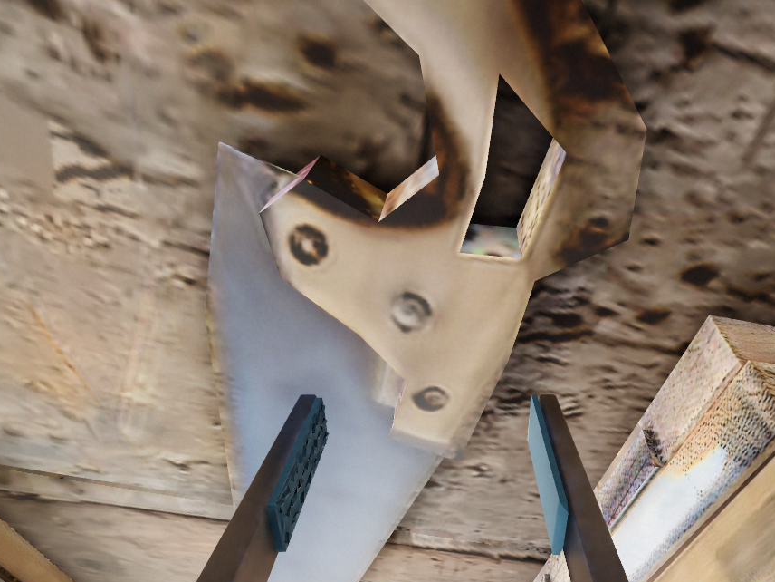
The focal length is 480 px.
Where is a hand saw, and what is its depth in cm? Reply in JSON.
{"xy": [338, 332], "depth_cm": 17.2}
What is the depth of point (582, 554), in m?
0.12
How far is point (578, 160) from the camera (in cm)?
11.9
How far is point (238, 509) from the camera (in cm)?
12.6
